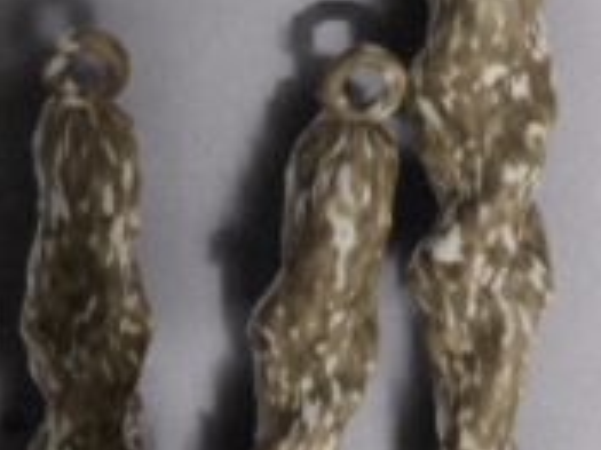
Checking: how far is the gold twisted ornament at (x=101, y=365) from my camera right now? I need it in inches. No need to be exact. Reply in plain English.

From the lens, the gold twisted ornament at (x=101, y=365) is about 6 inches away.

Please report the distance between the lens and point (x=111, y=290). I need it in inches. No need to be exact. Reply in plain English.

The distance between the lens and point (x=111, y=290) is 6 inches.

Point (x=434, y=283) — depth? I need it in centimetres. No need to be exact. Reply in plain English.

Point (x=434, y=283) sits 16 centimetres from the camera.

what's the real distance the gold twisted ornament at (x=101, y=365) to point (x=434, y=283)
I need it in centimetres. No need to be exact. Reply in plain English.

A string stretched from the gold twisted ornament at (x=101, y=365) to point (x=434, y=283) would measure 3 centimetres.

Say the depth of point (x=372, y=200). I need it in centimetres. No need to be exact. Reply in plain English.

In camera coordinates, point (x=372, y=200) has a depth of 15 centimetres.

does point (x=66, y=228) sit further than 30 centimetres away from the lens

no

